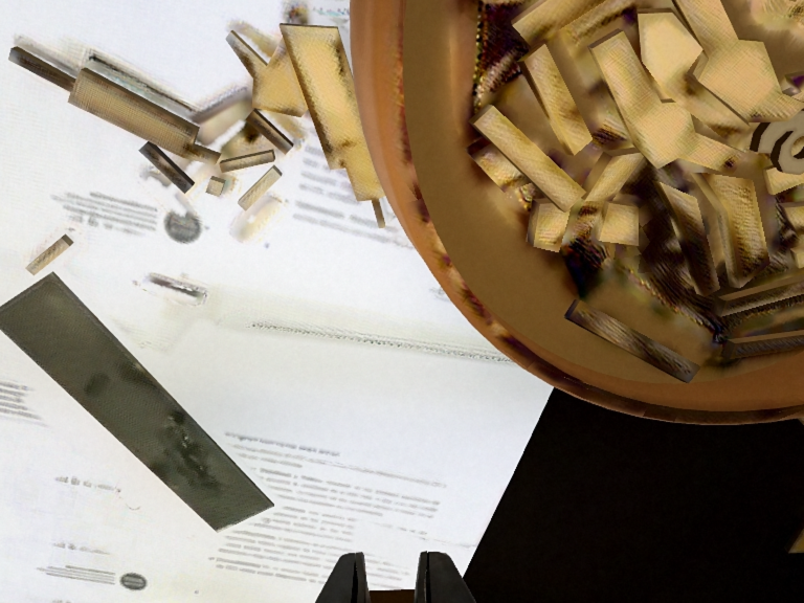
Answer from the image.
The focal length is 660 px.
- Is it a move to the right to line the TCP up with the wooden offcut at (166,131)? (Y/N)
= N
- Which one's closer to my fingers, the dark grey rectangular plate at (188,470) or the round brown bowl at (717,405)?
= round brown bowl
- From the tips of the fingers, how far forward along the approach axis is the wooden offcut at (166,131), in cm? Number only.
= 8.5
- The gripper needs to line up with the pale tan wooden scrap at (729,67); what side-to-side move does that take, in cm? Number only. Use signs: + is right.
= 6.7
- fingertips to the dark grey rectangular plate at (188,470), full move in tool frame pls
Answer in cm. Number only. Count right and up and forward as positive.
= -6.2, -5.3, 9.9
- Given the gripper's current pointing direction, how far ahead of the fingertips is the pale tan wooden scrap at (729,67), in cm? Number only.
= 6.2
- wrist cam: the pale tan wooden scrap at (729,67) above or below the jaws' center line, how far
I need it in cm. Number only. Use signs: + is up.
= 6.7
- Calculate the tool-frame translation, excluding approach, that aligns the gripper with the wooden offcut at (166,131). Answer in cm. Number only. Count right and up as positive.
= -5.0, 5.2
